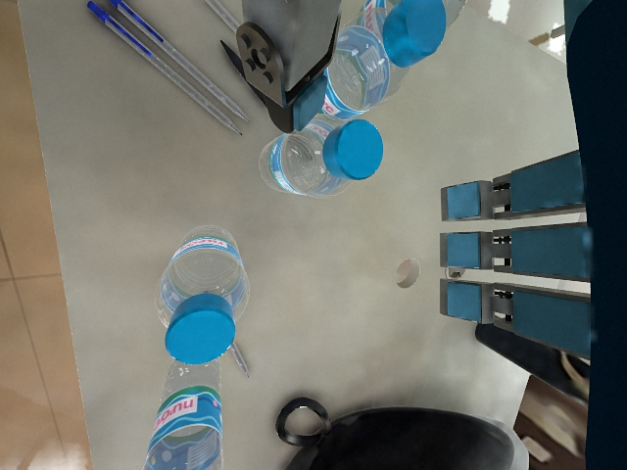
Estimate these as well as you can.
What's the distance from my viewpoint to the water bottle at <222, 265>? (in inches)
5.6 inches.
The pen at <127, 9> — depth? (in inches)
7.3 inches.
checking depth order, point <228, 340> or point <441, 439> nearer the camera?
Point <228, 340>.
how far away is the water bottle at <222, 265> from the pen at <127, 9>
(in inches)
8.9 inches.
